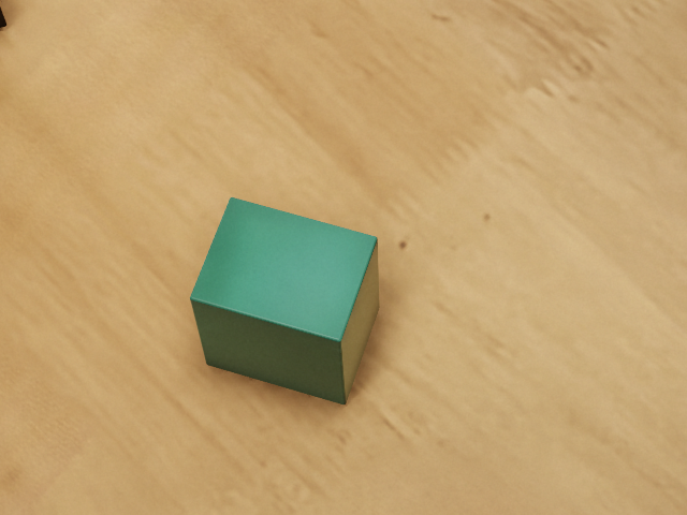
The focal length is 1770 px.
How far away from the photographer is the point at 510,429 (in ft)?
1.257

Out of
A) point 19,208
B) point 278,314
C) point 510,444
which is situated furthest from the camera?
point 19,208

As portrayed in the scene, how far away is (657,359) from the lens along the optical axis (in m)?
0.389

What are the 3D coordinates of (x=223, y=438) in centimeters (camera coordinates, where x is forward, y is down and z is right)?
(38.4, 3.9, -2.6)

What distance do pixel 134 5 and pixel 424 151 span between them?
0.272 ft

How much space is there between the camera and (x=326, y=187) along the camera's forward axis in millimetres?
412

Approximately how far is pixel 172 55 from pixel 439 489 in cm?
12.8

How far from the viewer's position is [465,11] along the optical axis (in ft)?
1.420

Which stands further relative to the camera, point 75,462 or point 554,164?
point 554,164

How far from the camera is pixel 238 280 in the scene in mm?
362

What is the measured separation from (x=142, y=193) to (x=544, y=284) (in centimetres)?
9.6

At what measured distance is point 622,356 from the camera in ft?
1.280

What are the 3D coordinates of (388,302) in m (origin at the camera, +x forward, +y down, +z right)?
(0.398, 0.010, 0.010)

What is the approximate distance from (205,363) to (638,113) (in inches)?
4.67

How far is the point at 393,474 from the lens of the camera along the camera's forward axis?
379 mm

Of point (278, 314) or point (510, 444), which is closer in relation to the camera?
point (278, 314)

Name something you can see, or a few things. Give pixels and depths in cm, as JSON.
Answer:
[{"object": "green block", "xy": [322, 300], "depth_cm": 36.0}]

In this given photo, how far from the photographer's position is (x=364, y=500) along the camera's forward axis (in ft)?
1.236
